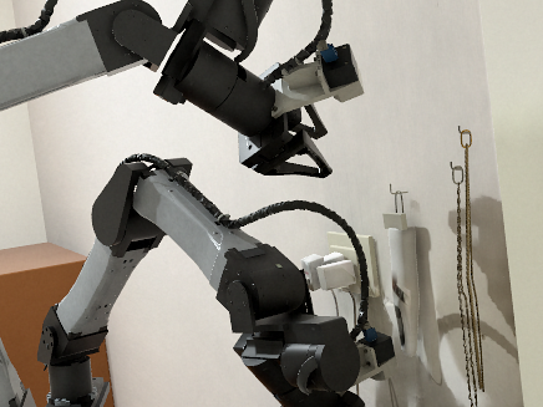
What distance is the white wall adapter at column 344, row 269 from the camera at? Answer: Approximately 42.9in.
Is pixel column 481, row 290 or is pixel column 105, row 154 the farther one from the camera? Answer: Probably pixel column 105, row 154.
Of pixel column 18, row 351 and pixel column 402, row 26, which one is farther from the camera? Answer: Pixel column 18, row 351 is the farther one.
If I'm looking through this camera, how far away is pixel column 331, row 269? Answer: It's about 42.5in away.
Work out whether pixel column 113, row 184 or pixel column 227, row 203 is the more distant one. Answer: Pixel column 227, row 203 sits farther back.
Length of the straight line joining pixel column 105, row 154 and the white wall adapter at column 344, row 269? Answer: It comes to 53.2in.
